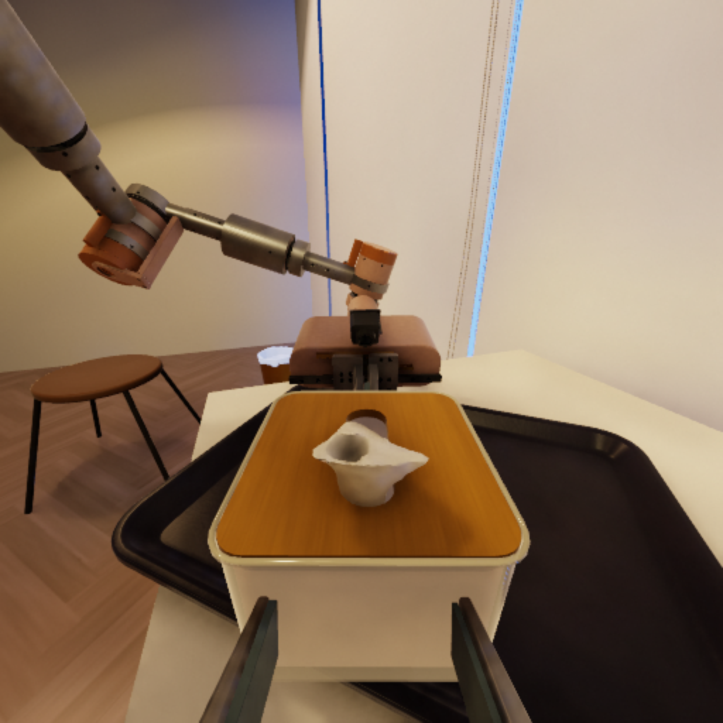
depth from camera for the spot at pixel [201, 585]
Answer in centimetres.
About 19.7 cm.
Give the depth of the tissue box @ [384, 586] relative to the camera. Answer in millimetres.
112 mm or so.
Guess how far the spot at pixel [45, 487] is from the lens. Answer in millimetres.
The spot at pixel [45, 487] sits about 1372 mm away.
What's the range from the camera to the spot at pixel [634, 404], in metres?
About 0.442 m from the camera.
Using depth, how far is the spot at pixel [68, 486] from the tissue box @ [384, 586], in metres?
~1.868 m
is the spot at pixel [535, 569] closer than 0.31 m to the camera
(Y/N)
Y.
